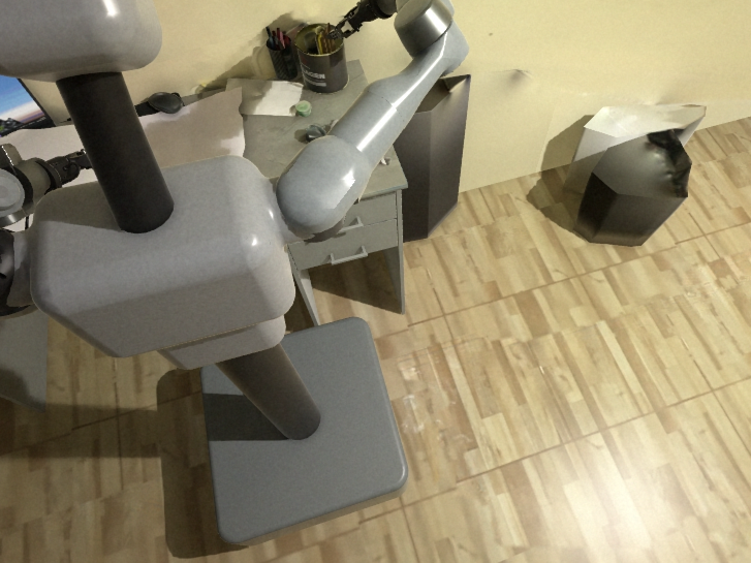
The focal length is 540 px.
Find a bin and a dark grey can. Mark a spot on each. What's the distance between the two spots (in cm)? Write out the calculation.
Bin: at (606, 214), depth ≈ 213.6 cm
Dark grey can: at (325, 67), depth ≈ 145.9 cm
Offset across the image ≈ 102.6 cm
Depth offset = 213.6 − 145.9 = 67.7 cm
Distance = √(offset across the image² + depth offset²) = √(102.6² + 67.7²) = 122.9 cm
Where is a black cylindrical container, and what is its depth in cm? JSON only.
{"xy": [285, 64], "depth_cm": 151.1}
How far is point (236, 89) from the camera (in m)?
1.505
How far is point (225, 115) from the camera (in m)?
1.463
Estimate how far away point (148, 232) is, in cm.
69.5
